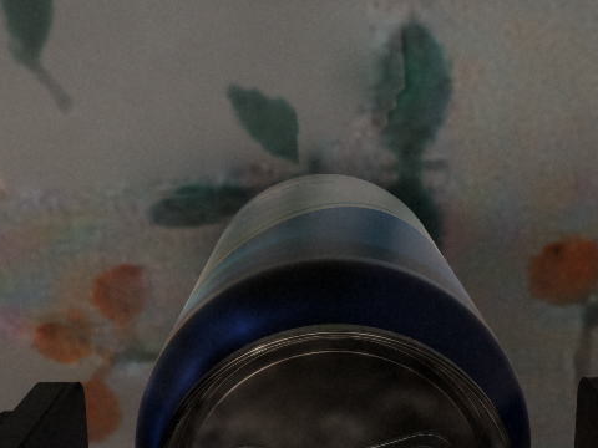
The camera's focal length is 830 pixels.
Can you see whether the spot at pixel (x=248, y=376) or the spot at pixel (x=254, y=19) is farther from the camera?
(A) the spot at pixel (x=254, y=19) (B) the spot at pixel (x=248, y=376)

A

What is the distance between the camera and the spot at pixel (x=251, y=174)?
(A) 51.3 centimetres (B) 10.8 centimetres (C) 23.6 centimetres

C

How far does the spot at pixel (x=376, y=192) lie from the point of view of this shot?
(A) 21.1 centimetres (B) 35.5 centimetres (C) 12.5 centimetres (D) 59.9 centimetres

A

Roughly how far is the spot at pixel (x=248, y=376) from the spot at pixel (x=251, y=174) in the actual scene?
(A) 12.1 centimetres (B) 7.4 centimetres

A

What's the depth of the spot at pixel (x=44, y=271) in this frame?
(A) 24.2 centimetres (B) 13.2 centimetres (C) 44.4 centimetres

A

